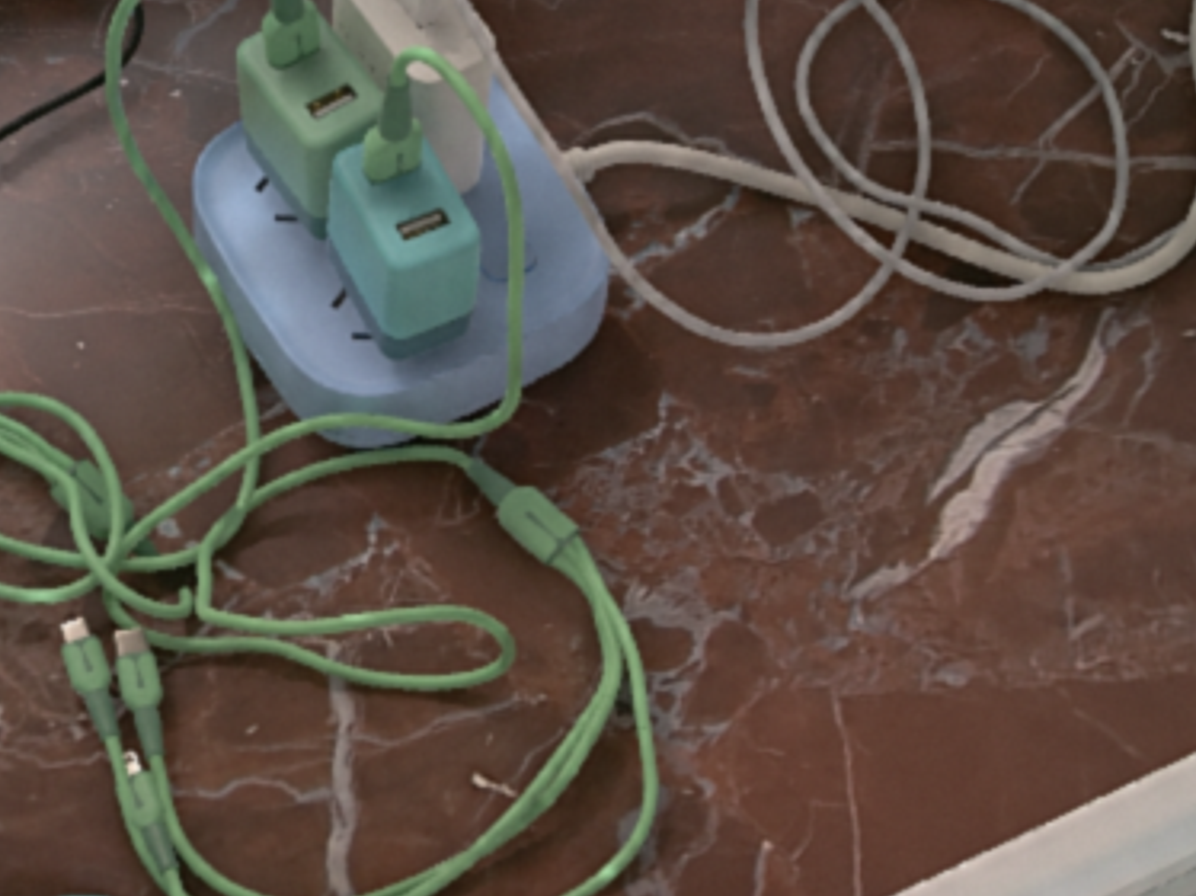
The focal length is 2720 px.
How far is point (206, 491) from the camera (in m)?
0.728
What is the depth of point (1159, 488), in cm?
75.5
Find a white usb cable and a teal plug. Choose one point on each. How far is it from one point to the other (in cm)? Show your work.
White usb cable: pixel (836, 216), depth: about 72.8 cm
Teal plug: pixel (417, 235), depth: about 68.1 cm
Difference in the image plane: about 11.0 cm
Depth difference = 72.8 - 68.1 = 4.7 cm
Distance = sqrt(difference in the image plane^2 + depth difference^2) = sqrt(11.0^2 + 4.7^2) = 12.0 cm
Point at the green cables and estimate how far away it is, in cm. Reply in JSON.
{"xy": [135, 683], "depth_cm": 69.2}
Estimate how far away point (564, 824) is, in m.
0.695
